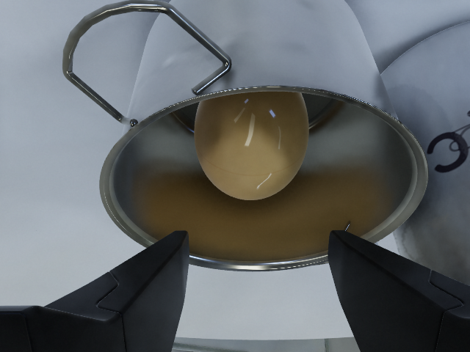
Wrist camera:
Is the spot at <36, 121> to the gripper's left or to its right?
left

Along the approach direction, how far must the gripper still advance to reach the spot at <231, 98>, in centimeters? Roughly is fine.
2 centimeters

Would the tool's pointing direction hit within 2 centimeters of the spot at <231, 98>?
nope

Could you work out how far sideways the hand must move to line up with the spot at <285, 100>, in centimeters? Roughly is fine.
1 centimeter right

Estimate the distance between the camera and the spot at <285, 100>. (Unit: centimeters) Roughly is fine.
12 centimeters

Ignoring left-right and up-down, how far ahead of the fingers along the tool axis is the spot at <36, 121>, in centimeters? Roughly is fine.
7 centimeters

